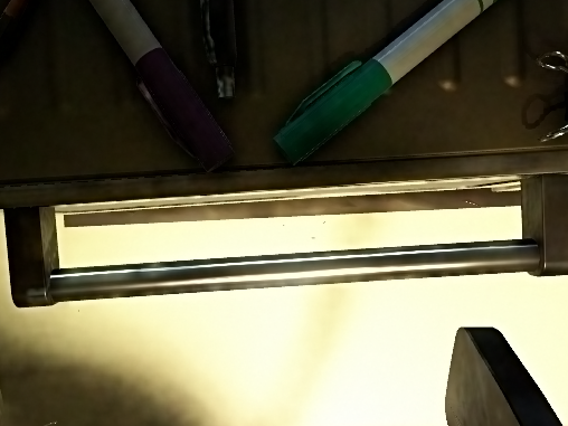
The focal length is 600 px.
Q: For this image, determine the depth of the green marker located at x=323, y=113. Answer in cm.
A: 25.3
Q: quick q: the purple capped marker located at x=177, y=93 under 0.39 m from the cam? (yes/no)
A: Yes.
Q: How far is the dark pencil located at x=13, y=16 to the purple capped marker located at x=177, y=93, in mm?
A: 79
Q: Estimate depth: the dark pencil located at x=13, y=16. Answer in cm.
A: 25.5
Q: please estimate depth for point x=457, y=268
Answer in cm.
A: 27.9
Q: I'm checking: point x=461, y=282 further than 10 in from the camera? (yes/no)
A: Yes.
